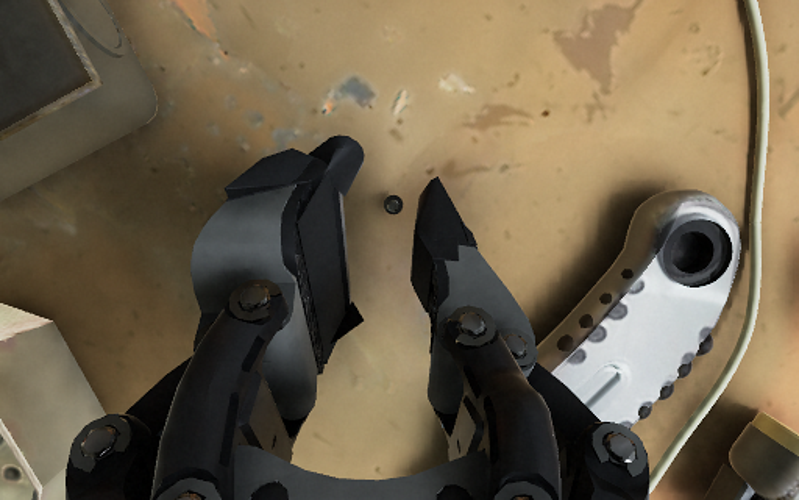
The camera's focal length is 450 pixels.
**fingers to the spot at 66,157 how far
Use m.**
0.103 m.

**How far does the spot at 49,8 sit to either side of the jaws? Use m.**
0.076 m left.

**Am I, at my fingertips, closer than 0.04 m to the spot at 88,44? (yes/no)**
No.

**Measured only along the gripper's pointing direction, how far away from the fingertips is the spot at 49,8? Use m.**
0.010 m.

